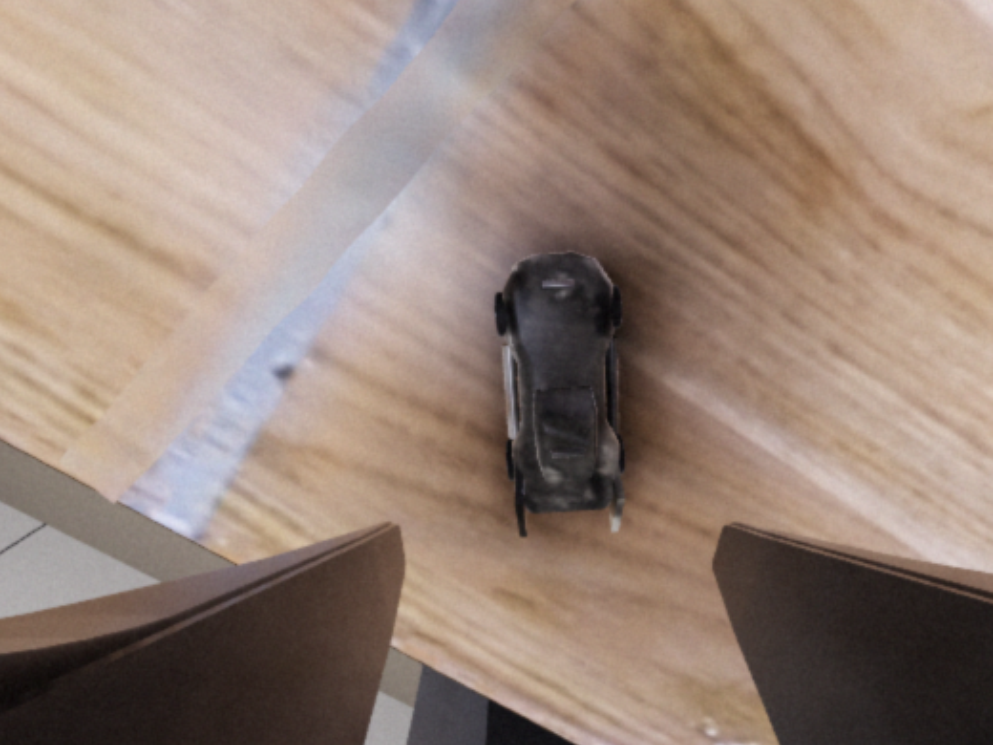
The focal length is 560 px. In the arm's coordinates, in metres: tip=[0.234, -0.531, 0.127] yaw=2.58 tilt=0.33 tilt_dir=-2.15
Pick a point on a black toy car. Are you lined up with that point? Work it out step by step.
Black toy car: at (571, 451)
Spot straight below the gripper: (548, 466)
Offset right in the image ≈ 0.005 m
Offset up in the image ≈ 0.005 m
Image right, in the arm's axes = (cos(yaw), sin(yaw)) = (cos(2.58), sin(2.58)) = (-0.846, 0.533)
Image up, in the arm's axes = (-sin(yaw), cos(yaw)) = (-0.533, -0.846)
Move = offset right × image right + offset up × image up = 0.005 × (-0.846, 0.533) + 0.005 × (-0.533, -0.846) = (-0.007, -0.002) m
New position = tip + move = (0.234, -0.531) + (-0.007, -0.002) = (0.227, -0.533) m
Length of the move = √((-0.007)² + (-0.002)²) = 0.007 m
Lined up (within 0.02 m)? 0.007 < 0.02, so yes
